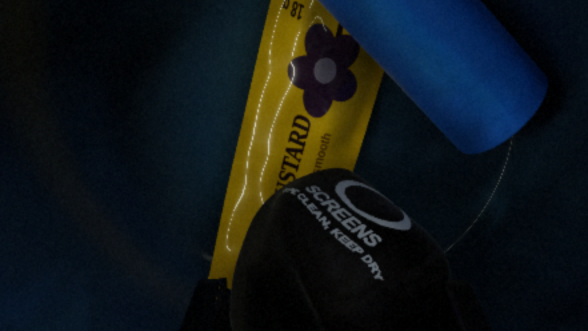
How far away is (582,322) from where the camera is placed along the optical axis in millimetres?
178

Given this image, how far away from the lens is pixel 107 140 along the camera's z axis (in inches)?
8.10

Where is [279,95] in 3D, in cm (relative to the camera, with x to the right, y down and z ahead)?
(-0.4, -1.9, 19.8)

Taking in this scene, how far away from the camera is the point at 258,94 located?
0.659 ft

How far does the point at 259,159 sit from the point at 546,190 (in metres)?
0.080

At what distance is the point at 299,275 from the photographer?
0.168m

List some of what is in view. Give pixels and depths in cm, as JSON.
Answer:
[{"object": "blue cylinder", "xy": [404, 38], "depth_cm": 16.8}]

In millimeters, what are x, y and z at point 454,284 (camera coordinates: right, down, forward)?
(39, 29, 174)

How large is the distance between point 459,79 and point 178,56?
0.080 m

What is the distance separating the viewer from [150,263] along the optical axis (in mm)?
210

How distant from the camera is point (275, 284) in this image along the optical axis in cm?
18.3

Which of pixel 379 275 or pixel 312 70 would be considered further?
pixel 312 70

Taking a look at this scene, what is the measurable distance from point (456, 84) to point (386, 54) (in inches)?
0.73

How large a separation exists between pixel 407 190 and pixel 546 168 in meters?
0.040

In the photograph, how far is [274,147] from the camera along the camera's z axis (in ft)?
0.662

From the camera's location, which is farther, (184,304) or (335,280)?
(184,304)

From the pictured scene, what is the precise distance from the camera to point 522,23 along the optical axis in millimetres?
187
